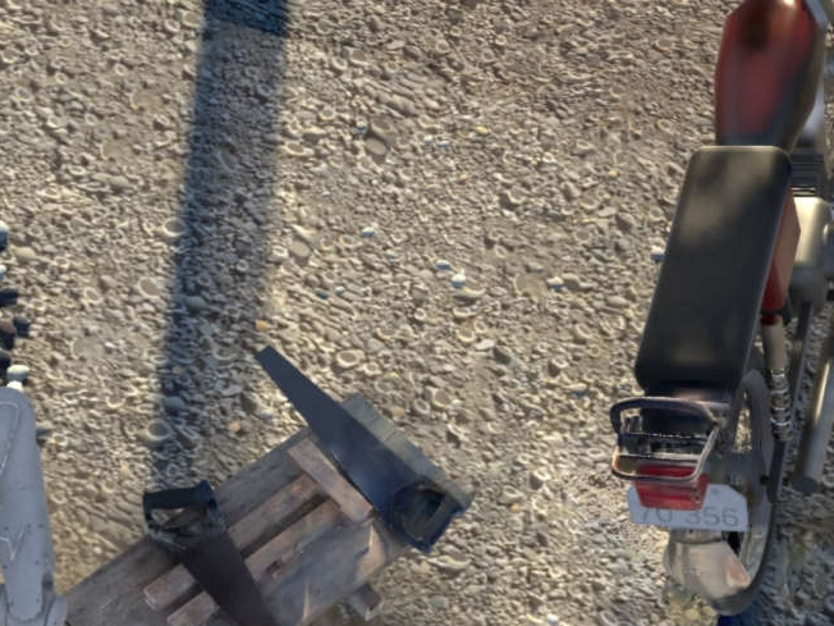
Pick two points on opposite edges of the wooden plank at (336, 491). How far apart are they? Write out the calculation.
Physical size ≈ 19.8 cm
Edges: (294, 445), (364, 520)
Size in the image = sqrt((364 - 294)^2 + (520 - 445)^2) = 103 px
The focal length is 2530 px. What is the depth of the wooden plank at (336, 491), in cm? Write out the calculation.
Distance = focal length * physical size / size in the image = 2530 * 19.8 / 103 = 486.3 cm
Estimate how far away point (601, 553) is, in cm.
550.7
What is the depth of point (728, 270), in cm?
500.7
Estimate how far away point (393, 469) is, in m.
4.677
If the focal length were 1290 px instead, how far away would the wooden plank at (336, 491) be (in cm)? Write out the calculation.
Distance = focal length * physical size / size in the image = 1290 * 19.8 / 103 = 248.0 cm
